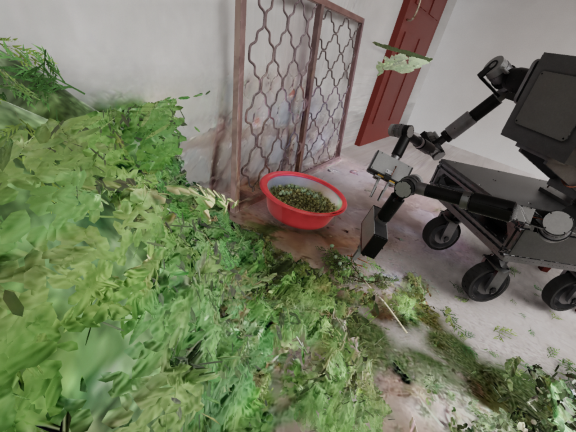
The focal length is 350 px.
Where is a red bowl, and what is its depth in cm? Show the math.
Location: (295, 214)
Opposite edges: (259, 187), (340, 214)
Size in pixels = √((340 − 259)² + (214 − 187)²) = 85 px
Real size ≈ 33.7 cm
Distance = focal length × real size ÷ size in pixels = 350 × 33.7 ÷ 85 = 138.8 cm
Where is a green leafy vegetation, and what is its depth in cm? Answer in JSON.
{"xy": [218, 355], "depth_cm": 65.3}
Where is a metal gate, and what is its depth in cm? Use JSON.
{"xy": [340, 11], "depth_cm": 164.4}
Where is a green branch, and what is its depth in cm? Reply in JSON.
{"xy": [383, 278], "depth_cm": 123.8}
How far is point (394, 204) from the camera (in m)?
0.986
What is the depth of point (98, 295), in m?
0.462
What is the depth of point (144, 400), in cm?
50.1
